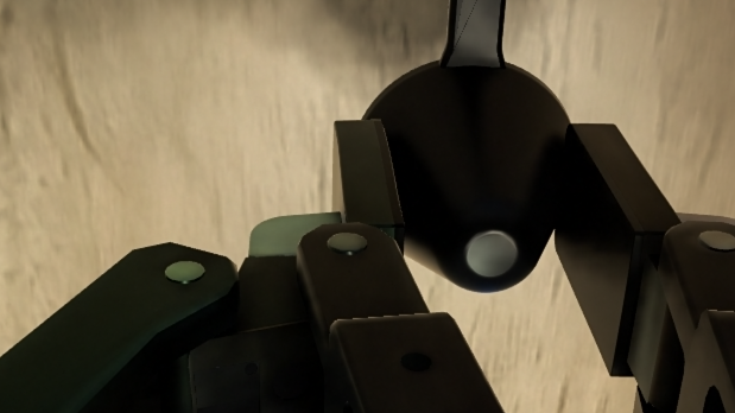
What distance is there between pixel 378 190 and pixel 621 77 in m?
0.10

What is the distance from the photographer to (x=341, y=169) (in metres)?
0.15

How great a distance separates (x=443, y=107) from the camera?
0.17m

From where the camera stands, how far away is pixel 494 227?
15.3 centimetres

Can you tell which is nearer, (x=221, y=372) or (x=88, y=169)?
(x=221, y=372)

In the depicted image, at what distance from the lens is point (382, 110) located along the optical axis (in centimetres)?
17.2

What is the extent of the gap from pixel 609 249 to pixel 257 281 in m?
0.05

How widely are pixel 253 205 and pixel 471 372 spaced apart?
0.14 metres

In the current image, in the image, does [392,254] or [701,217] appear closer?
[392,254]

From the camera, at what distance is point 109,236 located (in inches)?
9.19

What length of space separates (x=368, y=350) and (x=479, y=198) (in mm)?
57

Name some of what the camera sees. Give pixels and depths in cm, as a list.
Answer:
- black scoop [499,210]: 15.3 cm

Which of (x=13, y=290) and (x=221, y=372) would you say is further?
(x=13, y=290)

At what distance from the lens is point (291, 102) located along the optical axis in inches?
8.76

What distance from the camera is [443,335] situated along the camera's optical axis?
4.09 inches

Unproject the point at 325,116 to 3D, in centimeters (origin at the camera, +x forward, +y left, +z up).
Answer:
(22.4, 0.8, 1.8)

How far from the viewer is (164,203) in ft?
0.76

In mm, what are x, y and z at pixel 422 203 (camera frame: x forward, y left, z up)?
(160, -8, 0)
